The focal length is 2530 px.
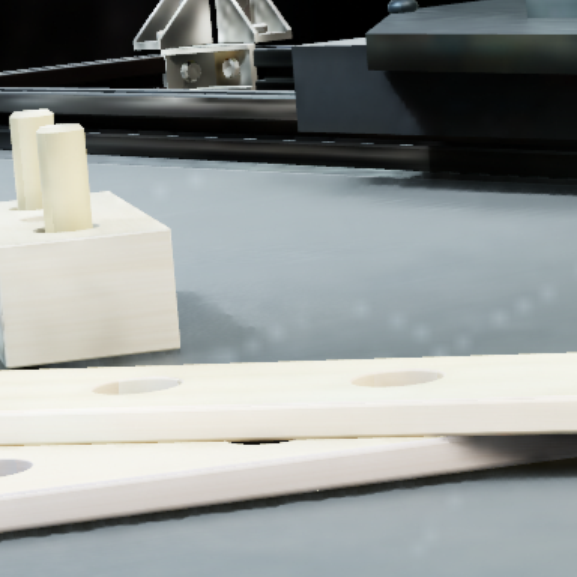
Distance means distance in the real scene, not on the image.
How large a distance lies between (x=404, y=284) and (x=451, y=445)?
6.70 inches

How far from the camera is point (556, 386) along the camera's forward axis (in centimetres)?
31.4

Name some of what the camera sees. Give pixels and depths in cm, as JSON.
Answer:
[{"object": "wooden block", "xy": [117, 286], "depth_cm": 42.2}]

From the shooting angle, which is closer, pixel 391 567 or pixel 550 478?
pixel 391 567

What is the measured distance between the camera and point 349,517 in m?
0.301

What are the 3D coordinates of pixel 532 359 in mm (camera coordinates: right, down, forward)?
(32, 9, 334)

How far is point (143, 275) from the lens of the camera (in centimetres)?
42.3

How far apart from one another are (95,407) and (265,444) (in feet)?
0.075

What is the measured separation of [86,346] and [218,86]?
0.635 metres

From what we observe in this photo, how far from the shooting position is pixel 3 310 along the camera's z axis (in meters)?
0.419

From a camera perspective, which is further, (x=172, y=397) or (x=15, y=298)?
(x=15, y=298)

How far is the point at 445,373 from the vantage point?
0.330m

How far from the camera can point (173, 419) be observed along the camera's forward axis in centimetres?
32.3

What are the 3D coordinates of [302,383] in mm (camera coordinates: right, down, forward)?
(2, 12, 330)

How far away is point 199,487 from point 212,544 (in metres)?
0.016

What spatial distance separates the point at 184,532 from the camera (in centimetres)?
30.0

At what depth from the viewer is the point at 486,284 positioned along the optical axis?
47.5 cm

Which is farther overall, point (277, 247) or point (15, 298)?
point (277, 247)
